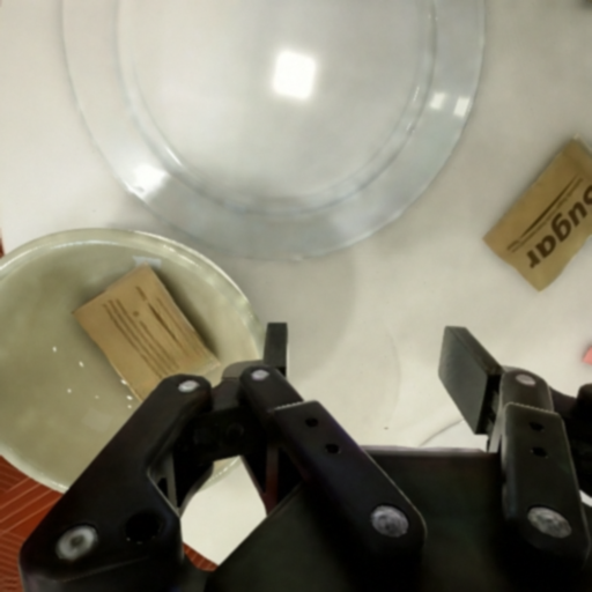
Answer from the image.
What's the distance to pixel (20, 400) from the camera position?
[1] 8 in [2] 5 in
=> [1]
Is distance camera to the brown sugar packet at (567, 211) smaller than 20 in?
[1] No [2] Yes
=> [2]
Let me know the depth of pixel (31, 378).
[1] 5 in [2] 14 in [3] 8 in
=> [3]
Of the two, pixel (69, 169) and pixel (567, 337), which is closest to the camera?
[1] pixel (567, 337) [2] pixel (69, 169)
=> [2]
